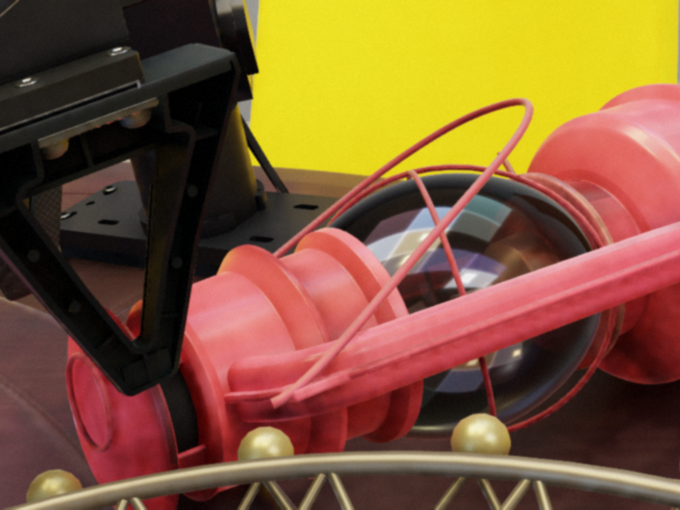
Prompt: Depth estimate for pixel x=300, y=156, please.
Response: 100 cm

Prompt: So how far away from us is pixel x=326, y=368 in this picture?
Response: 31 cm

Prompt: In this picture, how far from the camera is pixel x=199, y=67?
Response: 26 cm

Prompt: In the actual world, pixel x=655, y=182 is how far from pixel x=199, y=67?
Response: 20 cm

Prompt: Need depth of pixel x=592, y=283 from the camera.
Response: 34 cm

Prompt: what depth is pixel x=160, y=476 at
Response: 26 cm

